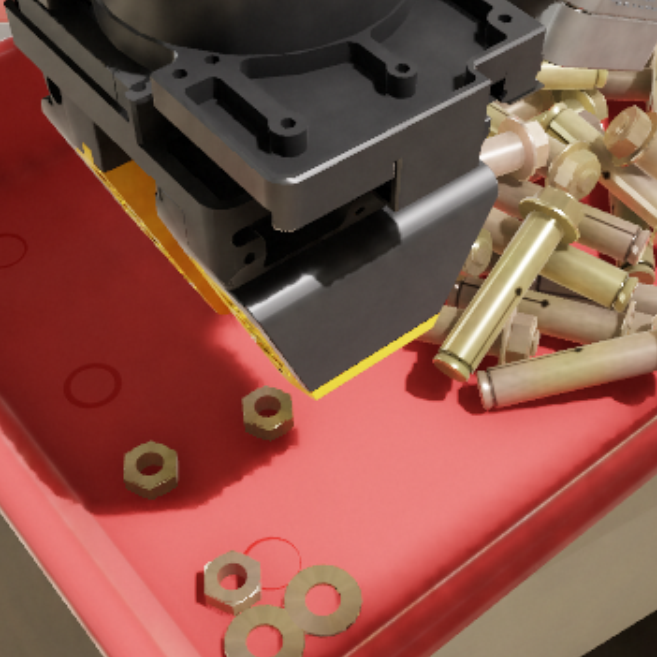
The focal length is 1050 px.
Between the surface at column 131, row 206 and the metal nut at pixel column 281, row 427, the one that comes first in depth is the surface at column 131, row 206.
A straight line from the metal nut at pixel column 281, row 427 to the surface at column 131, row 206 would be 3.2 in long.
The camera sees the metal washer at pixel column 302, row 581 at a depth of 10.0 in.
